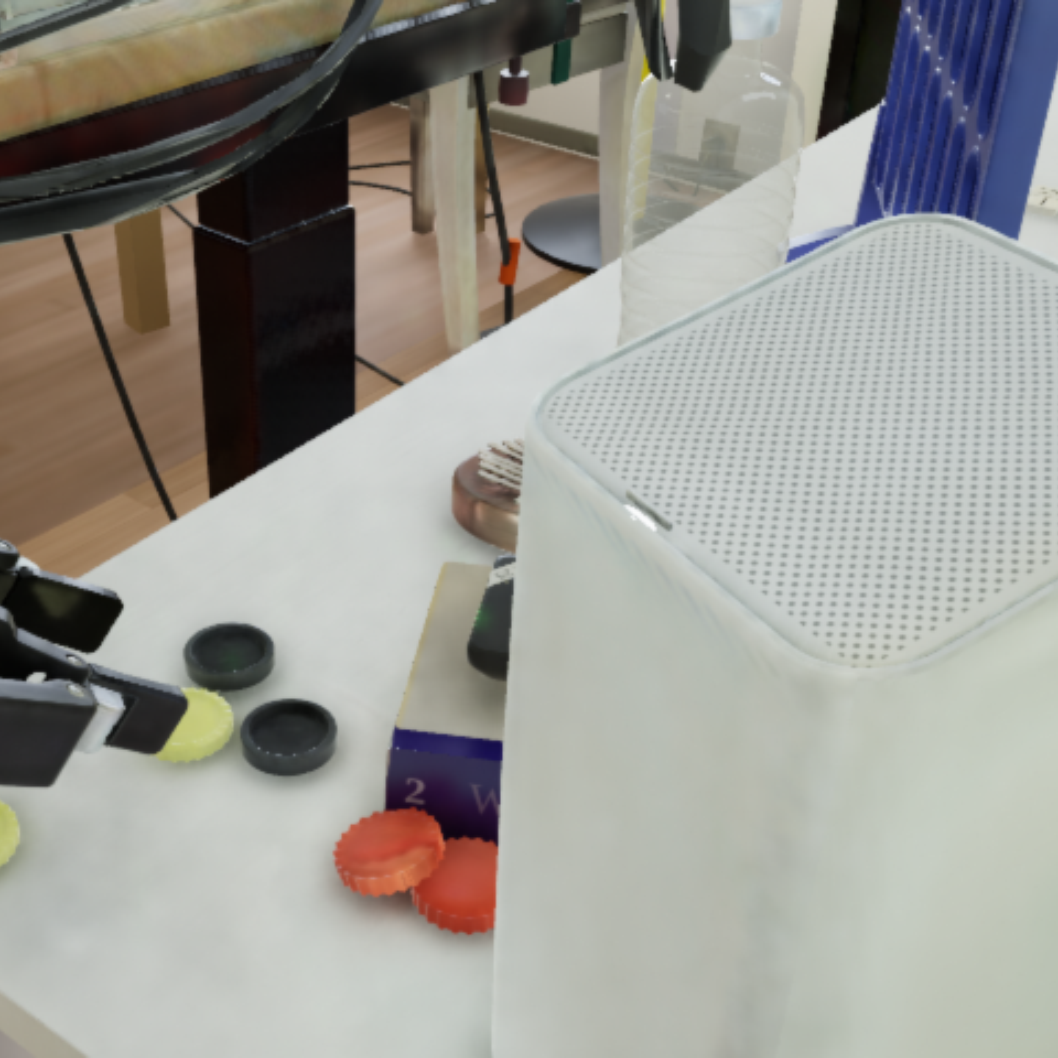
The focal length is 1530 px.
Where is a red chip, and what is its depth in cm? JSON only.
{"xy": [411, 838], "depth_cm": 44.7}
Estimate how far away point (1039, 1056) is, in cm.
30.7
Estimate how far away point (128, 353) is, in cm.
213.7
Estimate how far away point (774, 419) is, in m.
0.28
